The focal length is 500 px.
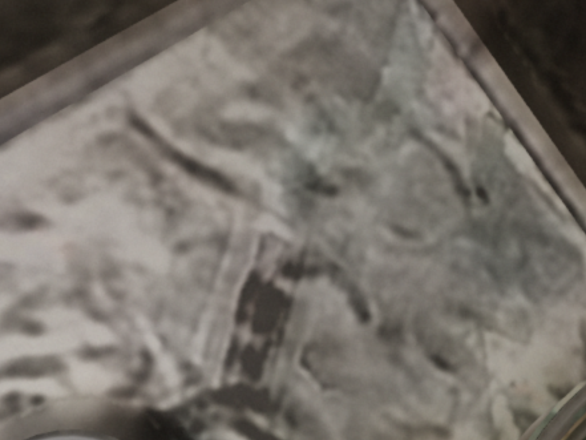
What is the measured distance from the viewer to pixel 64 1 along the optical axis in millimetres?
211

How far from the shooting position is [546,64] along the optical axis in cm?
20.9

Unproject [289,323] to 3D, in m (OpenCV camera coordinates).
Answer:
(0.001, 0.047, 0.220)

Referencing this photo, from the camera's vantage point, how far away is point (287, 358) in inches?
8.53

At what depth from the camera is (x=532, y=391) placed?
211 millimetres

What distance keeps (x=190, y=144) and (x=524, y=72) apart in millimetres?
151

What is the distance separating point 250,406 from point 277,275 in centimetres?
5.7

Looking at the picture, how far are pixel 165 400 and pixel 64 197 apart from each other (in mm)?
90

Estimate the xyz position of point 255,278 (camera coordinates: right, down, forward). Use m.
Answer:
(-0.013, 0.027, 0.225)

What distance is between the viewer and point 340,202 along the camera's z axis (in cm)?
23.2

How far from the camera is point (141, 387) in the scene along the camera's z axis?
215 mm

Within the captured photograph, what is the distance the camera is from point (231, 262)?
226 mm

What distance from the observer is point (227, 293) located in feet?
0.732

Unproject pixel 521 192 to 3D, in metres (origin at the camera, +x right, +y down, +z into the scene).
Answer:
(0.114, -0.014, 0.233)

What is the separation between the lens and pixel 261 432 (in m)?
0.210
